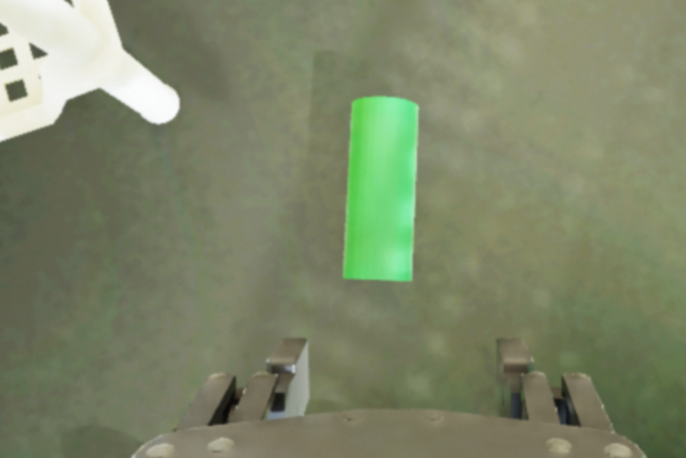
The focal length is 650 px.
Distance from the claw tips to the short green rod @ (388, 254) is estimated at 3.8 in.
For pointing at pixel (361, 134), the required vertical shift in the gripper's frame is up.
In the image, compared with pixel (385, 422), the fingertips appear higher.
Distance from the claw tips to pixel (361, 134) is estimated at 5.1 in.
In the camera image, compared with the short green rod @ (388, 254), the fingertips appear lower.
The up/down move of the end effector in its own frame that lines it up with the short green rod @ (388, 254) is 0.5 in up.
